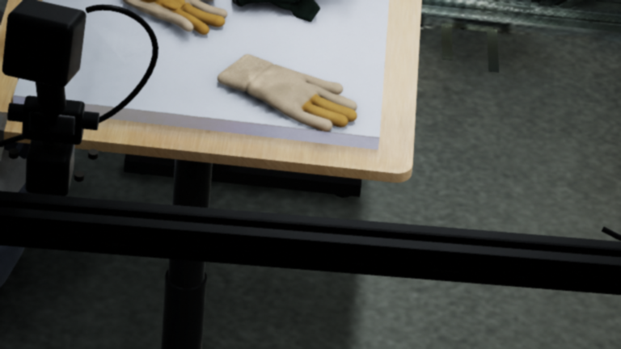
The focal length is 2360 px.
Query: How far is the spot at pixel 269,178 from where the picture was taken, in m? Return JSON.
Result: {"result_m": 4.1}
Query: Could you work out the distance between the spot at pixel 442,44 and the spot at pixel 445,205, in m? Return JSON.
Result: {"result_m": 0.5}
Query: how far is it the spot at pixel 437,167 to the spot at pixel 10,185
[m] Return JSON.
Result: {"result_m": 0.9}
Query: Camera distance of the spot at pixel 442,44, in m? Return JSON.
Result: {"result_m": 4.5}
